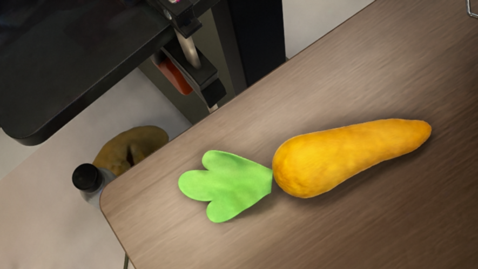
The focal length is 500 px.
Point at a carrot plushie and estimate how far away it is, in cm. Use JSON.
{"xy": [334, 162], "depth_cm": 31.8}
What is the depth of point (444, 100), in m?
0.352
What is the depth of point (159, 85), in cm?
121.8
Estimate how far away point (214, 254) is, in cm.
34.5
